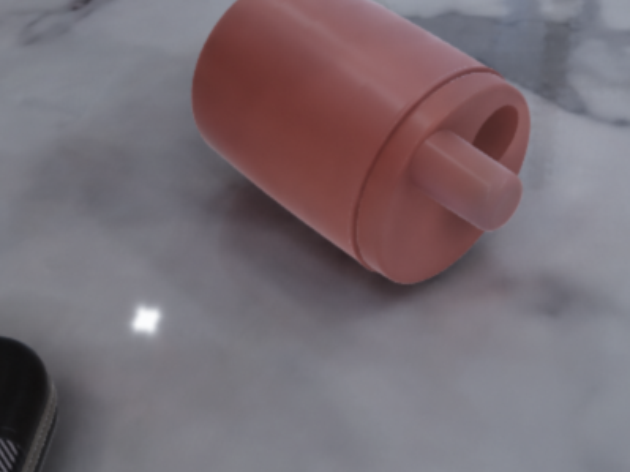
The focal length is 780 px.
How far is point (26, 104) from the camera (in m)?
0.24
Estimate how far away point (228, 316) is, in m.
0.18
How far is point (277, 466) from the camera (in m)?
0.15
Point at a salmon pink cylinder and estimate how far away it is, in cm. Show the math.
Location: (280, 103)
Opposite edges: (294, 214), (429, 31)
Apparent span = sqrt((429 - 294)^2 + (214 - 31)^2) = 227 px
Physical span ≈ 5.2 cm
Distance = focal length * physical span / apparent span = 780 * 5.2 / 227 = 17.9 cm
